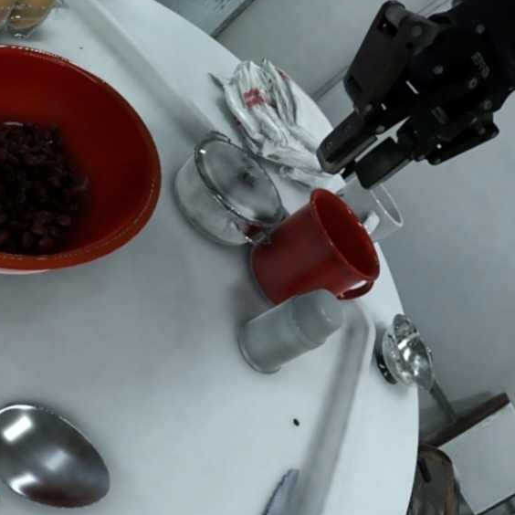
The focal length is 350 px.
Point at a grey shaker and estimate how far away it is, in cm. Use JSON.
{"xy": [263, 347], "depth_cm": 24.0}
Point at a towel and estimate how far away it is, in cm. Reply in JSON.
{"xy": [300, 121], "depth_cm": 40.3}
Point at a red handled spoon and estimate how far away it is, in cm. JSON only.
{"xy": [20, 454], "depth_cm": 11.3}
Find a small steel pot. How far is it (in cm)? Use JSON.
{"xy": [220, 227], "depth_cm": 27.2}
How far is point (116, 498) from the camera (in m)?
0.14
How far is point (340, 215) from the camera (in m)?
0.32
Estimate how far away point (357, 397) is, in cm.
28.2
